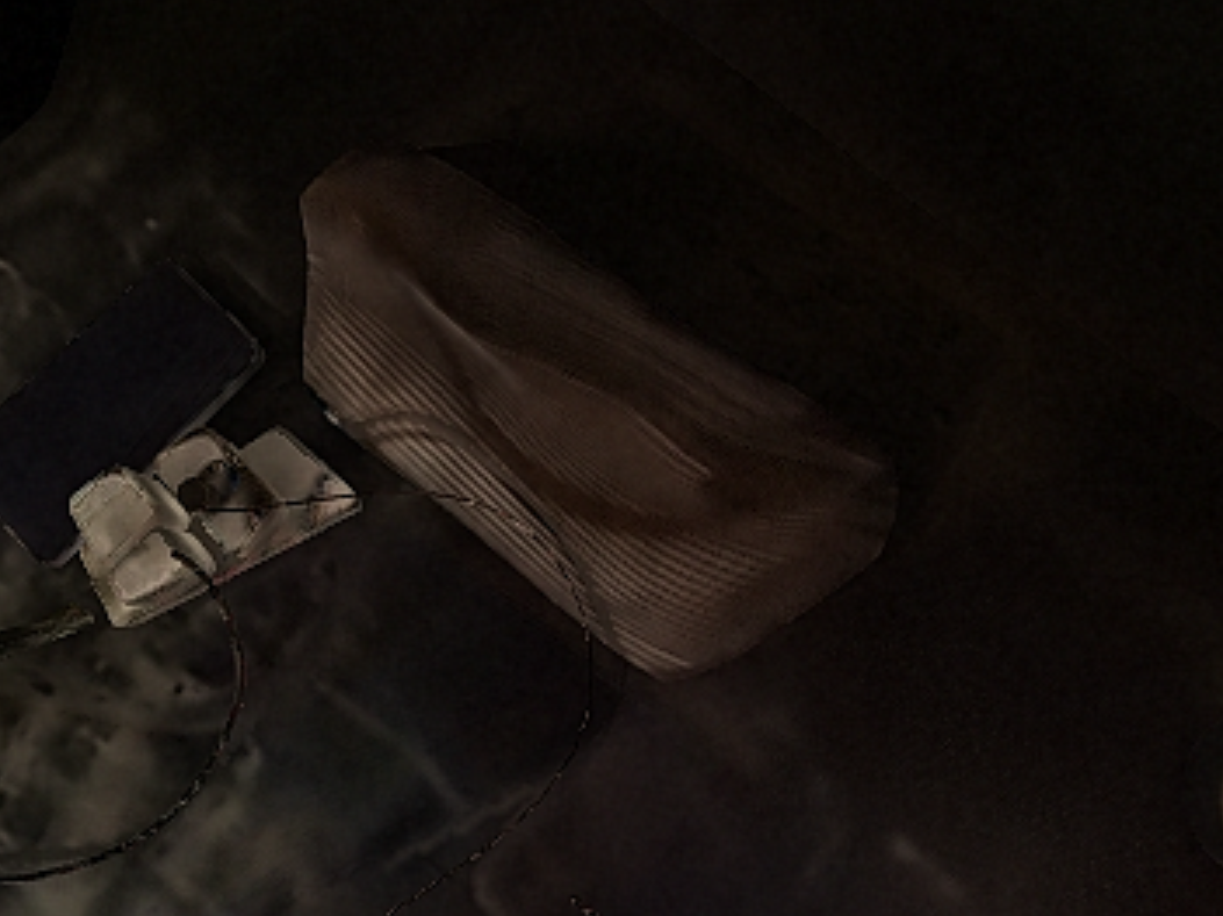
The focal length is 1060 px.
Q1. The brown striped pouch length? Give it in cm.
A1. 26.7 cm

Q2. Determine the distance from the white charger at pixel x=228, y=475 to the brown striped pouch at pixel x=555, y=350. Give it in cm.
A2. 14.2 cm

Q3. Say which is more distant from the camera: the brown striped pouch or the white charger at pixel x=228, y=475.
A3. the white charger

